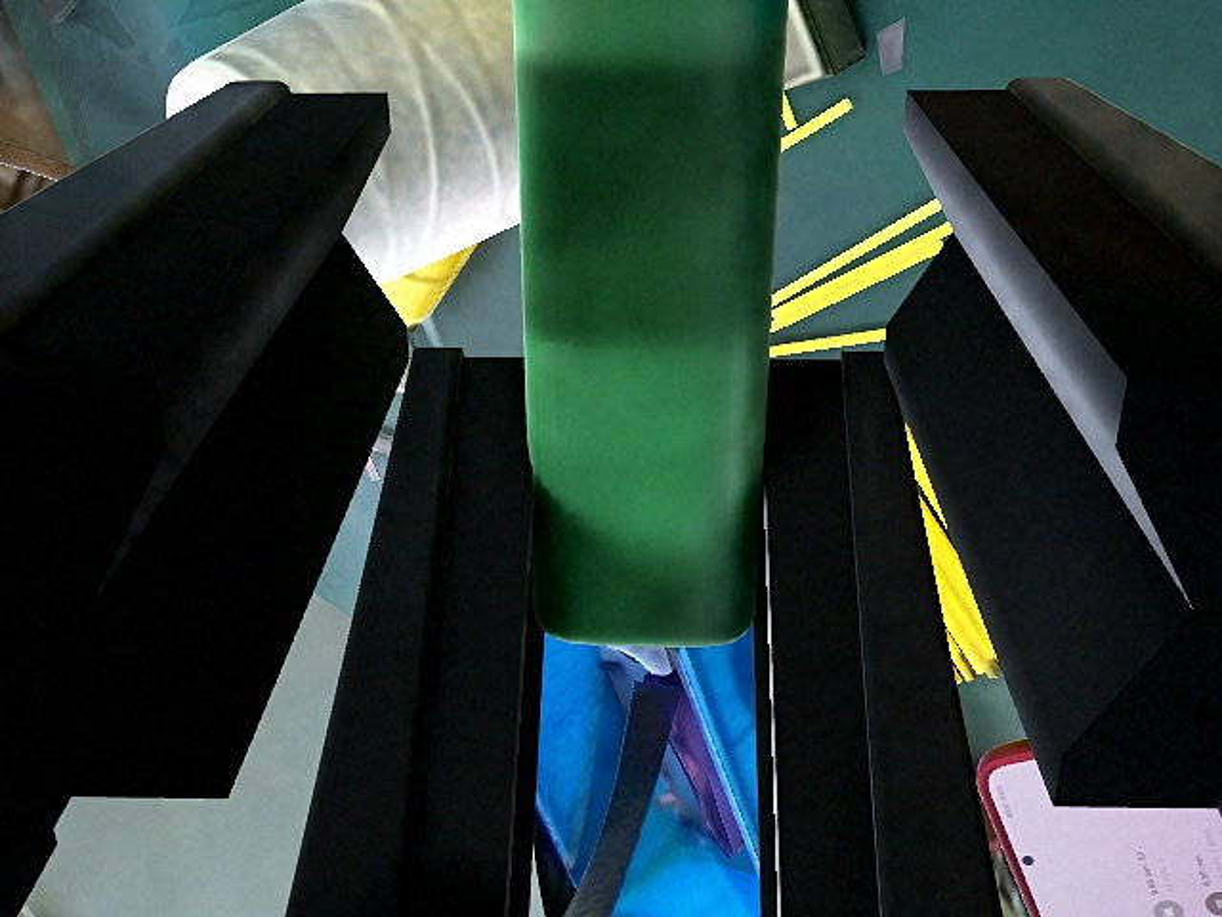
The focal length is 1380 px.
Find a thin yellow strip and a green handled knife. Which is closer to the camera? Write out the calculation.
Thin yellow strip: pixel (894, 255), depth ~ 51.1 cm
Green handled knife: pixel (661, 541), depth ~ 12.6 cm
Comparison: 12.6 < 51.1
Answer: green handled knife
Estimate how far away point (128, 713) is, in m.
0.063
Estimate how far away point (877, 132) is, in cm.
49.1
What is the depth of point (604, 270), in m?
0.115
